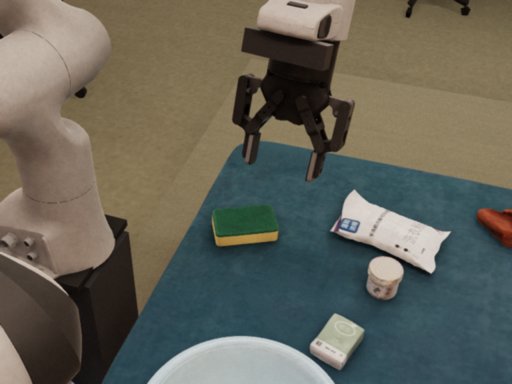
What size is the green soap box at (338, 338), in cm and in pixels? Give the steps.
Physical size ≈ 7.6 cm
Opposite edges: (322, 361), (350, 321)
Size in pixels = √((350 - 322)² + (361 - 321)²) = 49 px
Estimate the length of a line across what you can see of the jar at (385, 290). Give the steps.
Physical size ≈ 4.9 cm
Opposite edges: (366, 285), (396, 293)
Size in pixels = √((396 - 366)² + (293 - 285)²) = 31 px
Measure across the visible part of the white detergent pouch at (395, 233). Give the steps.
Physical size ≈ 17.8 cm
Opposite edges: (342, 210), (437, 251)
Size in pixels = √((437 - 342)² + (251 - 210)²) = 103 px
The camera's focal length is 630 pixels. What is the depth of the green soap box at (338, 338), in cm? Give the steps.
Distance = focal length × physical size / size in pixels = 630 × 7.6 / 49 = 97.7 cm
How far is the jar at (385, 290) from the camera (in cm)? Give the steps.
Distance = focal length × physical size / size in pixels = 630 × 4.9 / 31 = 99.6 cm
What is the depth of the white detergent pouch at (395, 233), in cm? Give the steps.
Distance = focal length × physical size / size in pixels = 630 × 17.8 / 103 = 108.9 cm
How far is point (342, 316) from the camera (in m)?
0.982
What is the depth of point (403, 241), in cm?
107.2
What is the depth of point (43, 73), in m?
0.802
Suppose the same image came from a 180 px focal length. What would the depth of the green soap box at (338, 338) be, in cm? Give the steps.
Distance = focal length × physical size / size in pixels = 180 × 7.6 / 49 = 27.9 cm
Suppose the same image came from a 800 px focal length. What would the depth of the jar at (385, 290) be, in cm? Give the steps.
Distance = focal length × physical size / size in pixels = 800 × 4.9 / 31 = 126.5 cm
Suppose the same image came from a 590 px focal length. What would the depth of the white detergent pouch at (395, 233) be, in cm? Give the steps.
Distance = focal length × physical size / size in pixels = 590 × 17.8 / 103 = 102.0 cm
